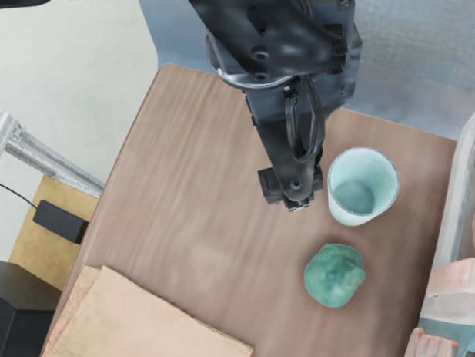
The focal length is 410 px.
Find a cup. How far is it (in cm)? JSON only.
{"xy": [366, 176], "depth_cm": 31.8}
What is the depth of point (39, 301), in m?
0.655
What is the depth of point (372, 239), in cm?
31.8
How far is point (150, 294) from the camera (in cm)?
31.5
